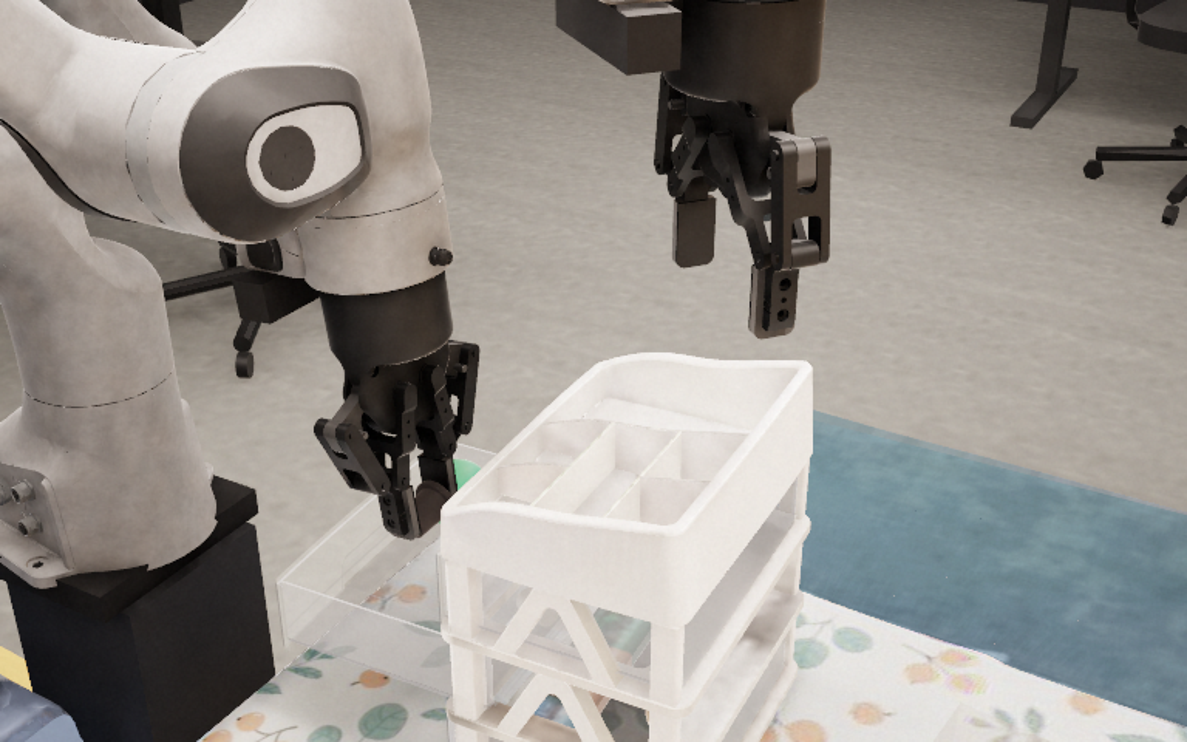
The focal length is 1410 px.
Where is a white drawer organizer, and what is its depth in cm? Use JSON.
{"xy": [662, 487], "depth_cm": 79.4}
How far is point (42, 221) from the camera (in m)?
0.932
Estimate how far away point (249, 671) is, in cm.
120.5
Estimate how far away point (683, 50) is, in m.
0.643
